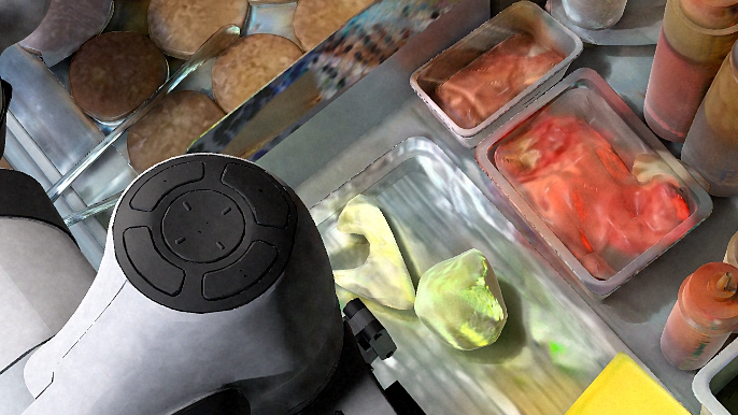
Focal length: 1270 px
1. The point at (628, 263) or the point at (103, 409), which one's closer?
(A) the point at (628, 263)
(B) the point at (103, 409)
(B)
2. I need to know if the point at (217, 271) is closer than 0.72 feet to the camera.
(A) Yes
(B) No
(B)
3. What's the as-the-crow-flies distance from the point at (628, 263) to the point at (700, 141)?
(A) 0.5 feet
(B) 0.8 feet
(A)
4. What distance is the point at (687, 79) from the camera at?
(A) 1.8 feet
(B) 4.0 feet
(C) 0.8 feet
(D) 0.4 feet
(B)
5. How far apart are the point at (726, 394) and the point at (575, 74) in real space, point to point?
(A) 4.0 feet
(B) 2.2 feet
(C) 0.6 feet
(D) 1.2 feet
(D)
